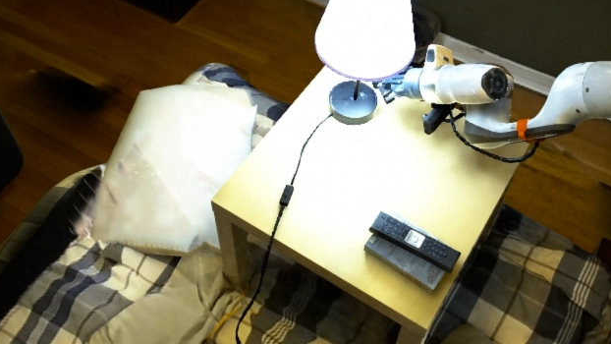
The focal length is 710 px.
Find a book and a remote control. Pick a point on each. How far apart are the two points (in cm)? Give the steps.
Book: at (418, 273), depth ≈ 146.4 cm
Remote control: at (409, 240), depth ≈ 148.5 cm
Difference in the image plane ≈ 6.8 cm
Depth difference = 148.5 - 146.4 = 2.1 cm
Total distance = √(difference in the image plane² + depth difference²) = √(6.8² + 2.1²) = 7.1 cm
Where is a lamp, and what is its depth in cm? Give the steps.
Position in the image: (359, 27)
Opposite edges: (315, 48), (414, 37)
Size in pixels = √((414 - 315)² + (48 - 37)²) = 100 px
Real size ≈ 21.6 cm
Depth = focal length · real size / size in pixels = 710 · 21.6 / 100 = 153.4 cm
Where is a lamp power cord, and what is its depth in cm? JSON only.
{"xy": [284, 199], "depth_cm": 158.6}
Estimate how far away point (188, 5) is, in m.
3.443
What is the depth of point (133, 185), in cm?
198.6
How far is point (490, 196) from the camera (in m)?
1.620
